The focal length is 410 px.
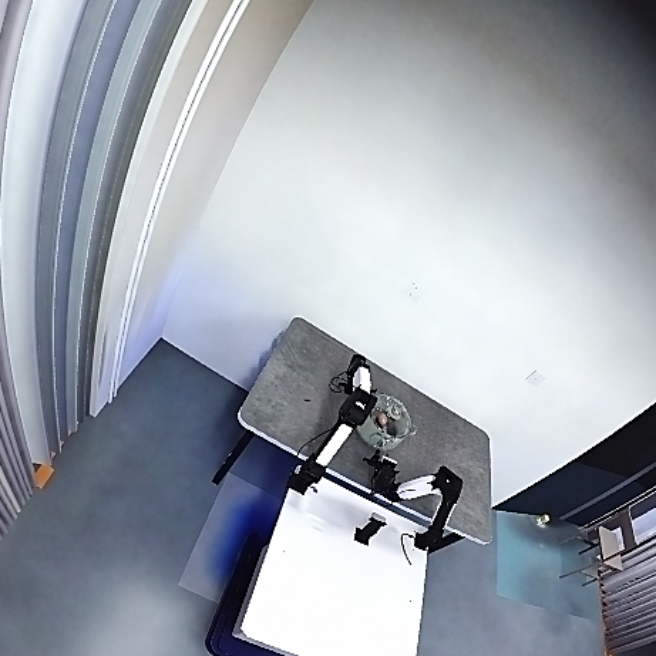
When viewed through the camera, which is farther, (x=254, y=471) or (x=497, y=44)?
(x=254, y=471)

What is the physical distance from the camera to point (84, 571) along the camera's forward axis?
1.446 metres

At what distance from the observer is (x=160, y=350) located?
251.0 centimetres

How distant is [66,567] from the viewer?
141.0 centimetres

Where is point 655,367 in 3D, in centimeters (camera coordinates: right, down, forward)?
(181.4, 20.3, 179.2)

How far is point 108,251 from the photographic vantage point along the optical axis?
4.195 feet

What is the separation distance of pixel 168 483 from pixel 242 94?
1873 millimetres

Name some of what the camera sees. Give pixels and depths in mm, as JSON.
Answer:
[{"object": "clear glass lid", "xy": [384, 409], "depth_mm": 1809}]

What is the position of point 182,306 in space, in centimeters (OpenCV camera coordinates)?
(-86.8, -13.2, 237.9)

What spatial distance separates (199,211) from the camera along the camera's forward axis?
190.1 cm

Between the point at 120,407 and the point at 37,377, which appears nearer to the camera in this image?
the point at 37,377

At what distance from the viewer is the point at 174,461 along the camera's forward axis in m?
2.076

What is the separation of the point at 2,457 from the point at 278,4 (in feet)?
6.005

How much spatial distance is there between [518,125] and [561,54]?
36.1 centimetres

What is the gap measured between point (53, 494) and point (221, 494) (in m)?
0.909

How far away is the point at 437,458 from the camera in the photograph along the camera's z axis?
78.35 inches

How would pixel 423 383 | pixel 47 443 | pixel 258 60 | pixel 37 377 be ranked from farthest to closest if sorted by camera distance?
pixel 423 383, pixel 47 443, pixel 258 60, pixel 37 377

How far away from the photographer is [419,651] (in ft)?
6.182
